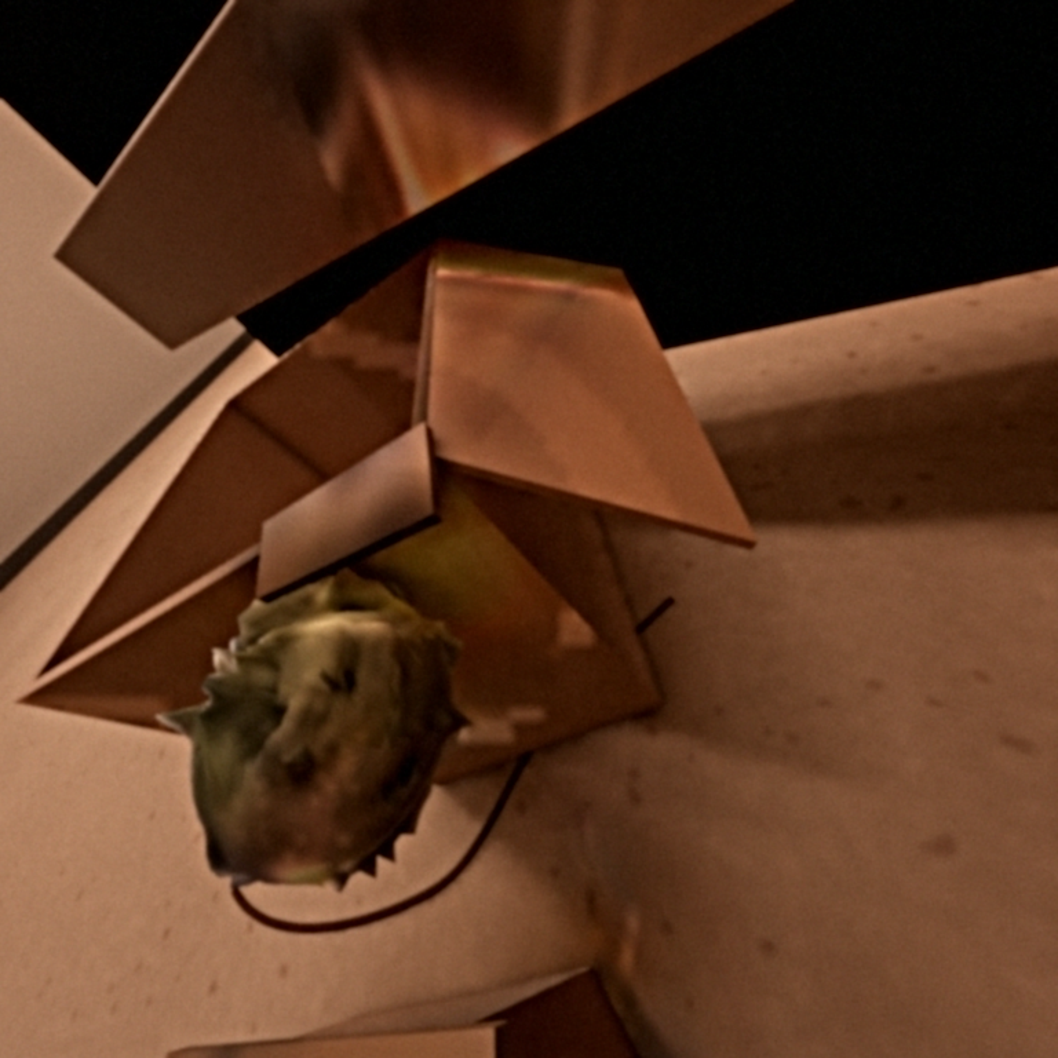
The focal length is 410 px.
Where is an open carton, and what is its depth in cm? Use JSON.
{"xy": [396, 402], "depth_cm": 39.4}
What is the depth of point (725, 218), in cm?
27.0
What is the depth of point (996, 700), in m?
0.245
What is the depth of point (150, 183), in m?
0.266
